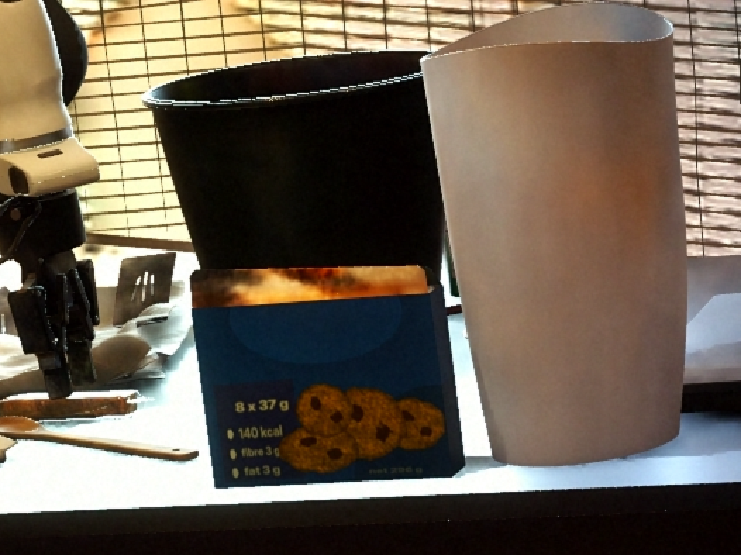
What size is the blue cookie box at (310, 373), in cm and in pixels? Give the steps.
Physical span ≈ 20.0 cm
Edge pixels: (200, 379), (453, 366)
Span in the image = √((453 − 200)² + (379 − 366)²) = 253 px
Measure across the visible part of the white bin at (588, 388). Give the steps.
Physical span ≈ 17.9 cm
Edge pixels: (452, 254), (685, 216)
Span in the image = √((685 − 452)² + (254 − 216)²) = 236 px
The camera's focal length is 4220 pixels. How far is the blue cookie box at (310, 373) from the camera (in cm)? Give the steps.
Depth = focal length × physical span ÷ span in the image = 4220 × 20.0 ÷ 253 = 333.6 cm
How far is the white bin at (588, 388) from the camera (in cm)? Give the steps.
Depth = focal length × physical span ÷ span in the image = 4220 × 17.9 ÷ 236 = 320.1 cm
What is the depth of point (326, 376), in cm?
323.0
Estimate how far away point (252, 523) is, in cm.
322.9
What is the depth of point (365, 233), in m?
3.51
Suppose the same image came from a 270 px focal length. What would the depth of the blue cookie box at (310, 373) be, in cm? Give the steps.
Depth = focal length × physical span ÷ span in the image = 270 × 20.0 ÷ 253 = 21.3 cm
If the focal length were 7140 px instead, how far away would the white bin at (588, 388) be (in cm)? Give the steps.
Depth = focal length × physical span ÷ span in the image = 7140 × 17.9 ÷ 236 = 541.6 cm
